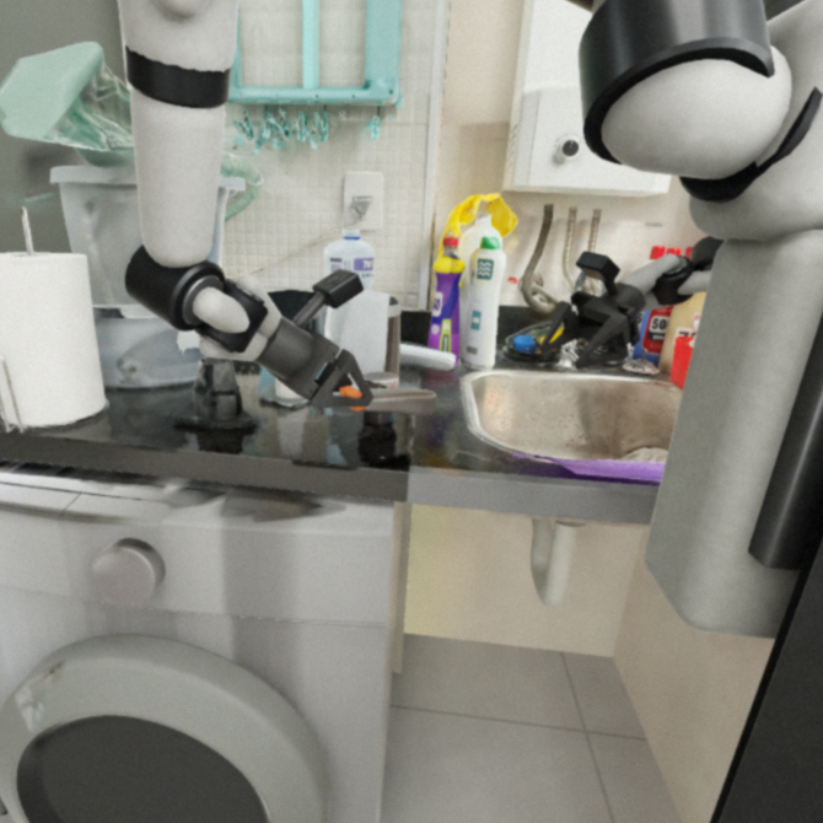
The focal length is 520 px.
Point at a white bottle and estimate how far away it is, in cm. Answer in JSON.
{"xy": [485, 311], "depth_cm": 103.8}
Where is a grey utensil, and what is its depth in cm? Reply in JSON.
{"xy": [415, 403], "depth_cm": 65.2}
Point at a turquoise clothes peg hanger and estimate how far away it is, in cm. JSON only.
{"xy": [390, 49], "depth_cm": 93.4}
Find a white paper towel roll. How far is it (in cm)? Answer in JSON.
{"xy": [43, 353], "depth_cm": 64.0}
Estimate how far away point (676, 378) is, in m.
0.98
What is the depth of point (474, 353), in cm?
106.9
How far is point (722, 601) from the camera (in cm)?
36.7
